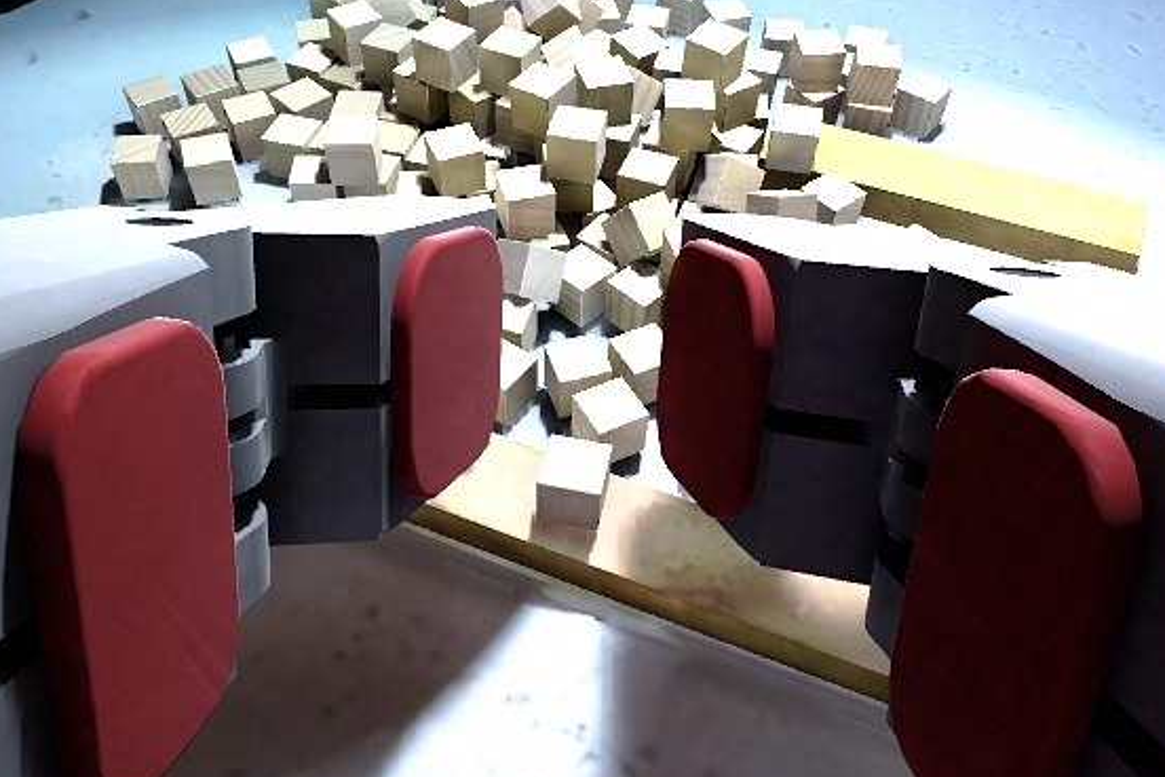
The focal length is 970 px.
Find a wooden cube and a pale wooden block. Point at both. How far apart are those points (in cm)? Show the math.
Wooden cube: at (355, 144), depth ≈ 19.7 cm
Pale wooden block: at (564, 463), depth ≈ 15.0 cm
Offset in the image plane ≈ 7.7 cm
Depth offset = 19.7 − 15.0 = 4.7 cm
Total distance = √(offset in the image plane² + depth offset²) = √(7.7² + 4.7²) = 9.0 cm
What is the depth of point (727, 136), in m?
0.217
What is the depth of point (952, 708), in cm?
6.6
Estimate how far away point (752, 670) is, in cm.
15.0
